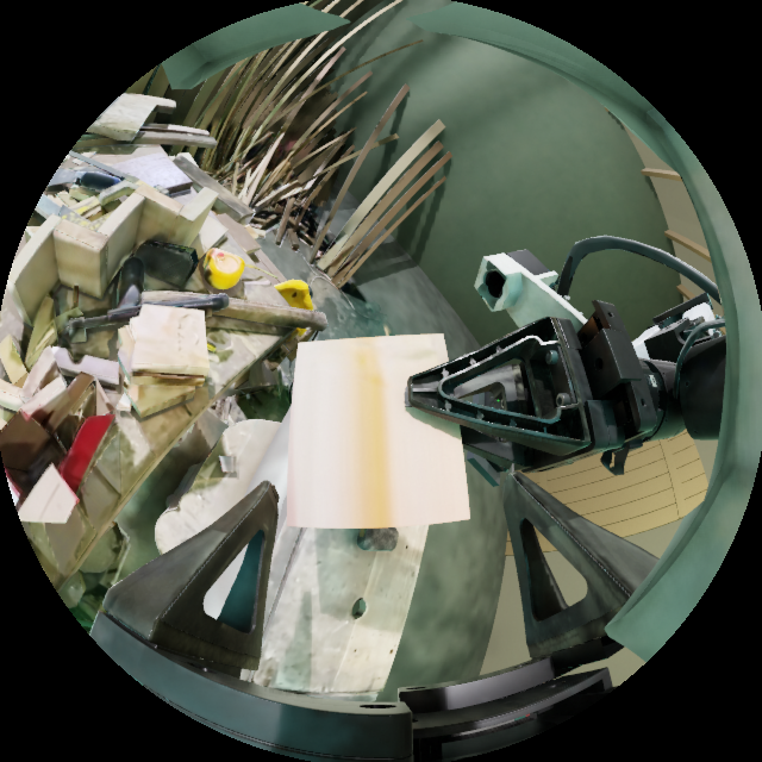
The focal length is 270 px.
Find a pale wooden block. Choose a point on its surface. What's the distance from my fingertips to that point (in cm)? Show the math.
Where the fingertips would meet: at (392, 493), depth: about 9.6 cm
Pale wooden block: at (338, 436), depth: about 10.8 cm
Forward = object depth - fingertip depth = 10.8 - 9.6 = 1.2 cm
Right of the fingertips: about -2.2 cm
Down from the fingertips: about -2.0 cm
Total distance = sqrt(forward^2 + right^2 + down^2) = sqrt(1.2^2 + (-2.2)^2 + (-2.0)^2) = 3.2 cm
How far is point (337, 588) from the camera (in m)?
0.156
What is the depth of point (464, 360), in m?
0.114
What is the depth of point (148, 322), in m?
0.177
